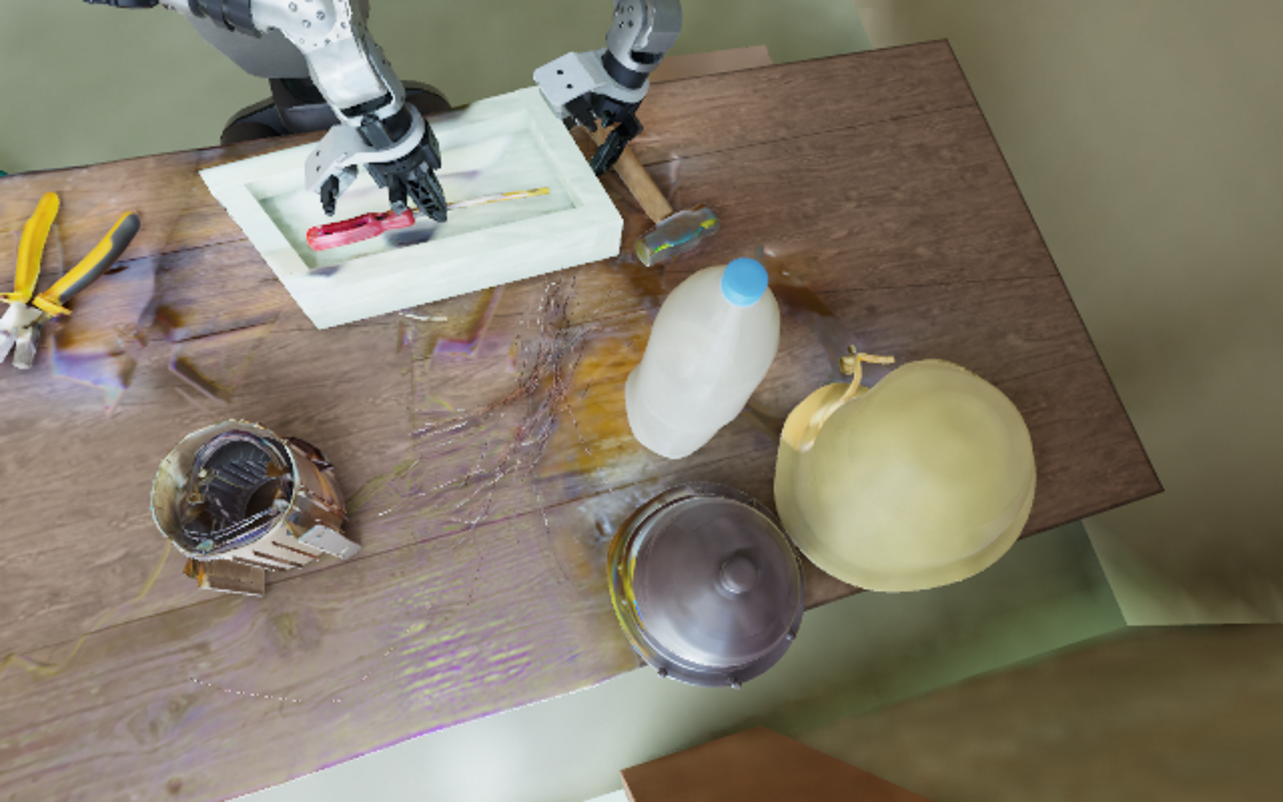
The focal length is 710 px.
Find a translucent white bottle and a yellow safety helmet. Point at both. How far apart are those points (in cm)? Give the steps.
Translucent white bottle: pixel (676, 406), depth ≈ 60.4 cm
Yellow safety helmet: pixel (951, 446), depth ≈ 64.7 cm
Difference across the image ≈ 25.6 cm
Depth difference = 64.7 - 60.4 = 4.3 cm
Total distance = √(difference across the image² + depth difference²) = √(25.6² + 4.3²) = 26.0 cm
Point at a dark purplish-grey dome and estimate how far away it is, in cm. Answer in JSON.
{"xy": [746, 598], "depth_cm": 58.3}
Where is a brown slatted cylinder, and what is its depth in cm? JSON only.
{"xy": [205, 510], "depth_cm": 60.4}
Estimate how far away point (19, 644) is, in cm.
64.8
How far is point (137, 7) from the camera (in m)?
0.516
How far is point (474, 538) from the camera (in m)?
0.723
